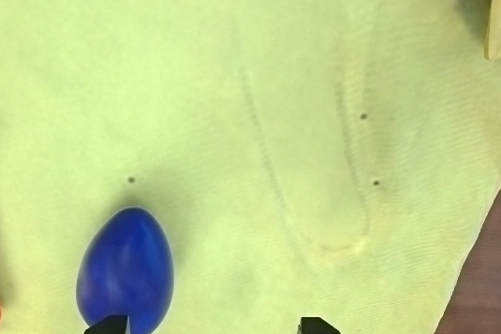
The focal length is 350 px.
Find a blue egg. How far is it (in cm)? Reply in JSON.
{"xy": [122, 277], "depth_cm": 12.0}
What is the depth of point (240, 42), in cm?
11.9
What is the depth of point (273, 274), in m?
0.167
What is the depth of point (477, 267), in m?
0.168
